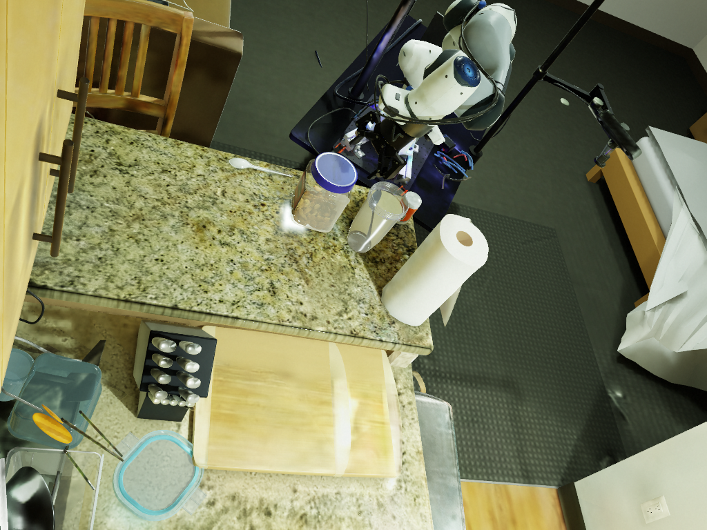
How much extra distance from the camera does the wooden chair at pixel <151, 14> have compared with the knife block at pixel <180, 375>?
[A] 0.4 m [B] 1.0 m [C] 0.6 m [D] 1.4 m
C
How much extra distance from the camera does the point at <485, 430> have compared with the wooden cutting board at pixel <248, 426>?
[A] 1.4 m [B] 0.7 m [C] 0.4 m [D] 0.2 m
A
How much extra distance from the camera does the point at <269, 135> have compared with the white paper towel roll at pixel <432, 275>?
[A] 1.1 m [B] 1.8 m
B
How much extra distance from the camera does the point at <230, 156> have compared with the point at <239, 459>?
[A] 0.2 m [B] 0.3 m [C] 0.6 m
B
How far away does the tall clear plastic container at pixel <367, 225> sit from the point where this was shot?
[A] 0.8 m [B] 3.2 m [C] 1.6 m
C
Which one's further back, the point at <357, 200> or the point at <251, 404>?
[A] the point at <357, 200> [B] the point at <251, 404>
A
Kindly provide the distance between the wooden chair at pixel <151, 14> and the white paper towel roll at pixel <432, 275>.
[A] 0.6 m [B] 1.1 m
B
Depth to the point at <65, 253>, please.
[A] 1.3 m [B] 2.0 m
A
